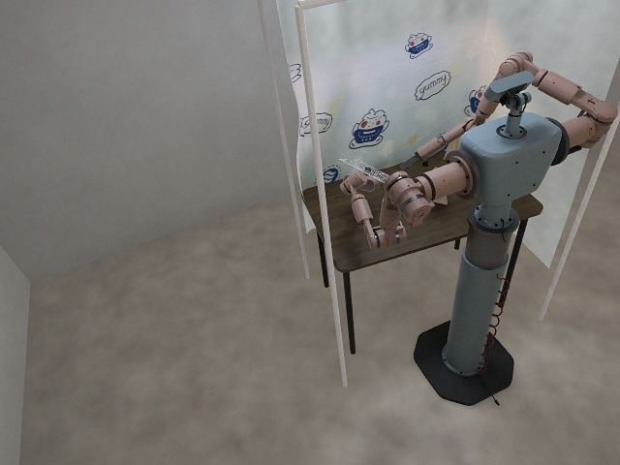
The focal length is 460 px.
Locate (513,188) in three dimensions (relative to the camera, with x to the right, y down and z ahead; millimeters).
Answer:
(665, -144, 1484)

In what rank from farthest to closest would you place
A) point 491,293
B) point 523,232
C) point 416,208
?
1. point 523,232
2. point 491,293
3. point 416,208

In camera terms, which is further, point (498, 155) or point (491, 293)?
point (491, 293)

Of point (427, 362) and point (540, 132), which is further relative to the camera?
point (427, 362)

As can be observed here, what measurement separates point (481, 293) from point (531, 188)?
52.4cm

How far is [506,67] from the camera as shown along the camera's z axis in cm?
164.5

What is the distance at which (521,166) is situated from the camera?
4.679 feet

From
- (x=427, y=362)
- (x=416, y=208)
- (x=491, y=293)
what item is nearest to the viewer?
(x=416, y=208)

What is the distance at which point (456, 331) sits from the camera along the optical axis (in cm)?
212.0

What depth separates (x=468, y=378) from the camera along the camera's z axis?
7.454 ft

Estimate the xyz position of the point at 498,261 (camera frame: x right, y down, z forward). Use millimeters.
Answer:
(727, 110, 1755)

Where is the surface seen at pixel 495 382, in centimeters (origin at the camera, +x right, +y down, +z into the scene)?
(91.4, 73.7, 224.2)

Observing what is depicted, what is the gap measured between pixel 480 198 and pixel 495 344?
1.185 m

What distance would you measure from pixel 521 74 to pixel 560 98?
315mm

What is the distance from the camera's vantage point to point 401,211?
1404 mm

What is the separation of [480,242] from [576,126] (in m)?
0.506

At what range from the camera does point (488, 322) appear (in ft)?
6.646

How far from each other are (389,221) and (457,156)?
0.314 m

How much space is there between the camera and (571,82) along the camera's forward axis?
1.580 metres

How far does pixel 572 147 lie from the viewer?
1.592m

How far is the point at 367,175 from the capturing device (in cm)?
206.4

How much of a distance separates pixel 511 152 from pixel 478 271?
577 mm

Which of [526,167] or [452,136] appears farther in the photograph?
[452,136]
